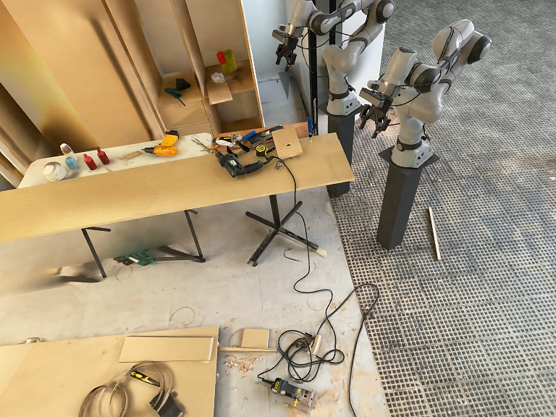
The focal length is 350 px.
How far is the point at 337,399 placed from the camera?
75.61 inches

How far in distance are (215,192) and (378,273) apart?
1.262 m

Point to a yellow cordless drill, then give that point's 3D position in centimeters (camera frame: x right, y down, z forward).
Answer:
(174, 135), at (-67.8, -47.8, 228.5)

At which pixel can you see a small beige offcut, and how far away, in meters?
(258, 339), 2.168 meters

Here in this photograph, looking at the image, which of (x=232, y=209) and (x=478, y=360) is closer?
(x=478, y=360)

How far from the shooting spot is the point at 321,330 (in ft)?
7.131

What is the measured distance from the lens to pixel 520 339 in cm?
207.0

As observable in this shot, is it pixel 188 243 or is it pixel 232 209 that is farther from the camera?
pixel 232 209

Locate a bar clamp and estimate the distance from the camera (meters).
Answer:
(245, 149), 2.094 meters

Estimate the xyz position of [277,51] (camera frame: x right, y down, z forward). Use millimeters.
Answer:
(-2, -867, 1924)

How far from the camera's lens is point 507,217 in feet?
8.646

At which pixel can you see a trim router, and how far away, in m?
(278, 389), 1.922 m

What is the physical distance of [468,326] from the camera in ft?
6.992

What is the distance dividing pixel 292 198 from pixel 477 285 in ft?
4.847

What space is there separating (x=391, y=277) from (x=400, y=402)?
76.4 cm

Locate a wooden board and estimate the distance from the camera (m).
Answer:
[280,136], 2.126 m

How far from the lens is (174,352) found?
2.118 metres

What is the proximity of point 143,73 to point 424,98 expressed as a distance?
1965 mm

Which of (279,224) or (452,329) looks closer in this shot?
(452,329)

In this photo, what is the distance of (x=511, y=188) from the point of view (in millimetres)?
2817

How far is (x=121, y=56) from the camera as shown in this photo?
7.978 ft

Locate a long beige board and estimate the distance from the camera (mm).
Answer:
(46, 205), 1984 mm

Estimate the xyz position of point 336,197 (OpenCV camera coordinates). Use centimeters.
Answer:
(47.7, -9.2, 284.9)
